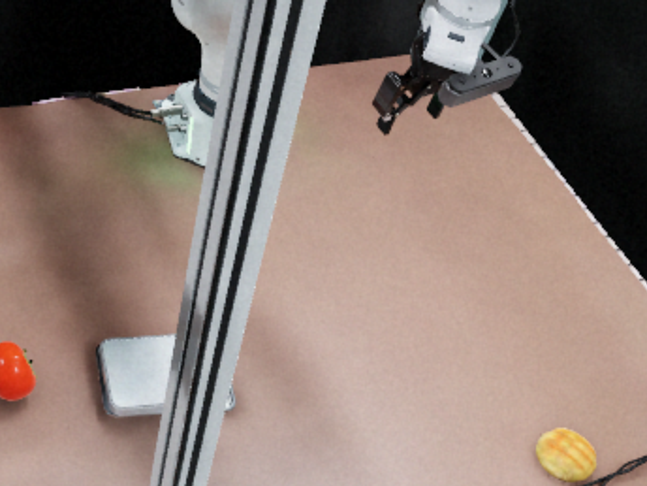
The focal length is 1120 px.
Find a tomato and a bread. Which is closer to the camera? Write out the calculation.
Tomato: at (14, 372), depth: about 163.5 cm
Bread: at (557, 451), depth: about 180.3 cm
Compare the depths: 163.5 < 180.3
Answer: tomato
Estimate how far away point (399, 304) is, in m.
1.989
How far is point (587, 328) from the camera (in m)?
2.041
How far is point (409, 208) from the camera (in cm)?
216.1
